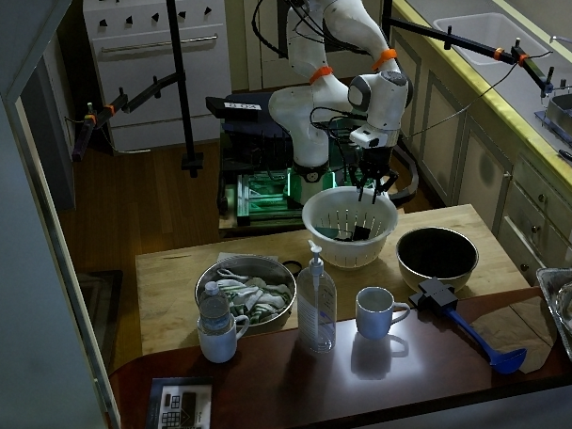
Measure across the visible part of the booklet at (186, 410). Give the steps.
Actual size ≈ 13.1 cm
Endpoints: (147, 410), (210, 410)
Size in the image = 210 - 147 = 63 px
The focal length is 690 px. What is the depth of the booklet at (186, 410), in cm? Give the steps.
Depth = focal length · actual size / size in the image = 690 · 13.1 / 63 = 143.5 cm
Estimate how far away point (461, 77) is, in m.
3.03
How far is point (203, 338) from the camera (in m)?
1.46
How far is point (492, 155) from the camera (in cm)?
285.4
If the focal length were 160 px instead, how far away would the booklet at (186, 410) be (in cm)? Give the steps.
Depth = focal length · actual size / size in the image = 160 · 13.1 / 63 = 33.3 cm
